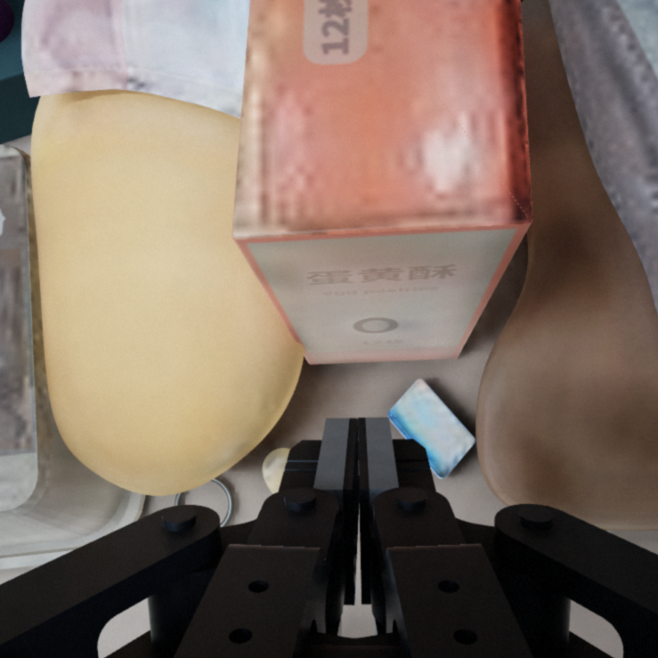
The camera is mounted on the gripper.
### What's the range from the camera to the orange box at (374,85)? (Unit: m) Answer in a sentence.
Seen from the camera, the orange box at (374,85) lies at a depth of 0.16 meters.

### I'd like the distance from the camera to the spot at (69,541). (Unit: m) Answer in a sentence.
The spot at (69,541) appears at a camera distance of 0.31 meters.

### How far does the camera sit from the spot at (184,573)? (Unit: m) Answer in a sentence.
The spot at (184,573) appears at a camera distance of 0.11 meters.

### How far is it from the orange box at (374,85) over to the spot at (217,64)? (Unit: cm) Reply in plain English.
Straight-line distance, the orange box at (374,85) to the spot at (217,64): 10 centimeters.

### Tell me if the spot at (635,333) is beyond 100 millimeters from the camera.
yep

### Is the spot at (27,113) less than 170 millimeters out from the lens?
nope

